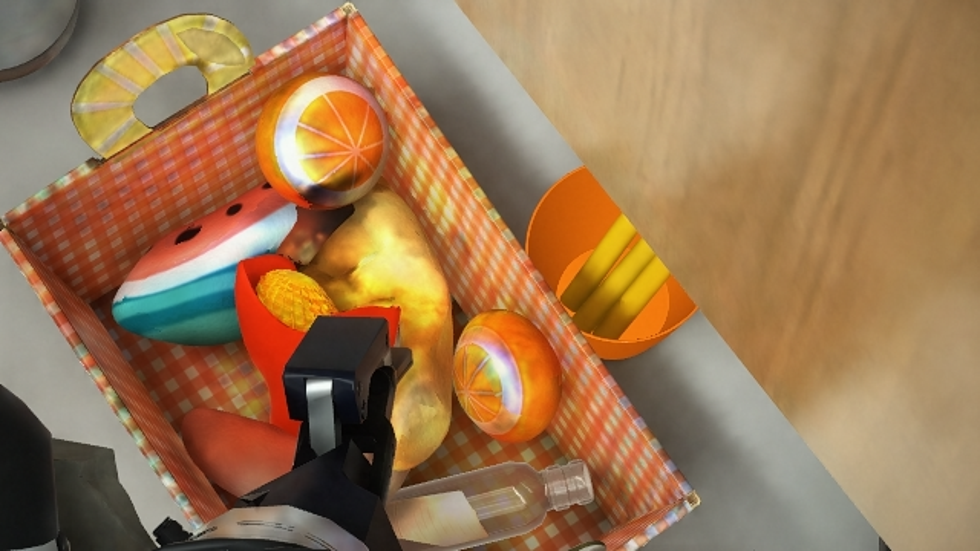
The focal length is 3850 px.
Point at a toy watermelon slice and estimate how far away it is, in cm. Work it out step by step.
Pixel: (193, 303)
Edges: (167, 342), (232, 200)
Apparent size = √((232 − 167)² + (342 − 200)²) = 156 px
Real size ≈ 6.8 cm
Depth = focal length × real size / apparent size = 3850 × 6.8 / 156 = 167.8 cm
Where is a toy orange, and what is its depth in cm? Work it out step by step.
Pixel: (506, 391)
Edges: (470, 321), (543, 431)
Apparent size = √((543 − 470)² + (431 − 321)²) = 132 px
Real size ≈ 5.6 cm
Depth = focal length × real size / apparent size = 3850 × 5.6 / 132 = 163.3 cm
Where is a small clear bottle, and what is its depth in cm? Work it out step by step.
Pixel: (478, 513)
Edges: (481, 468), (499, 539)
Apparent size = √((499 − 481)² + (539 − 468)²) = 73 px
Real size ≈ 3.1 cm
Depth = focal length × real size / apparent size = 3850 × 3.1 / 73 = 163.5 cm
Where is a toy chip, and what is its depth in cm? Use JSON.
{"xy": [625, 228], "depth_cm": 163.5}
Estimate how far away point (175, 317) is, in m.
1.60
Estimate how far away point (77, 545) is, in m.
1.32
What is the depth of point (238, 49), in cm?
158.3
